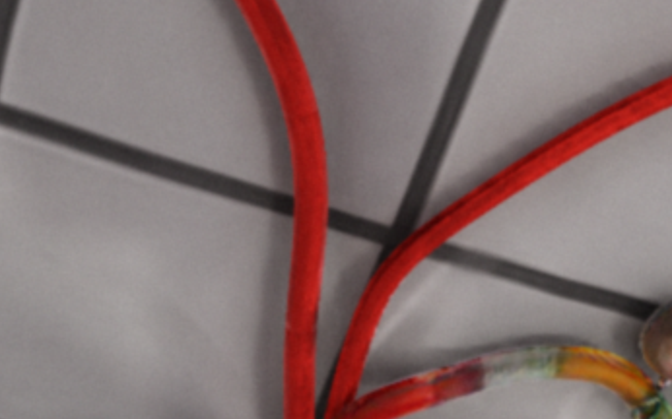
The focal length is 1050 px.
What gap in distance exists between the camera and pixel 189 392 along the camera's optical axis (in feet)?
0.40

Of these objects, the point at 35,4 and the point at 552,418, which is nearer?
the point at 35,4

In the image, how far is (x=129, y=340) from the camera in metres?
0.12

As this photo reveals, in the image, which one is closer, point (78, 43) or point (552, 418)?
point (78, 43)

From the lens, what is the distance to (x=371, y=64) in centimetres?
11.0

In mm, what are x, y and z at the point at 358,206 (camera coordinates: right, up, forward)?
(2, 0, 114)

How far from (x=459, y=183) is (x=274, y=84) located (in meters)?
0.02

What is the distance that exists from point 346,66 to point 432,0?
0.01 meters

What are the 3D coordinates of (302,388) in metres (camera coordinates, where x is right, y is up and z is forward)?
(-0.004, -0.020, 0.117)

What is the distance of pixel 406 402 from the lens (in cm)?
11.6

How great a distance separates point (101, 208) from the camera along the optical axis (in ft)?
0.37

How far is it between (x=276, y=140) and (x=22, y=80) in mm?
27

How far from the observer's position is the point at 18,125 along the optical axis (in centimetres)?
11.0

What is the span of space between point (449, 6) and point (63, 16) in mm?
39

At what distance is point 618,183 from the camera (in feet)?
0.38

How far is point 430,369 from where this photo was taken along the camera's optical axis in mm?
123
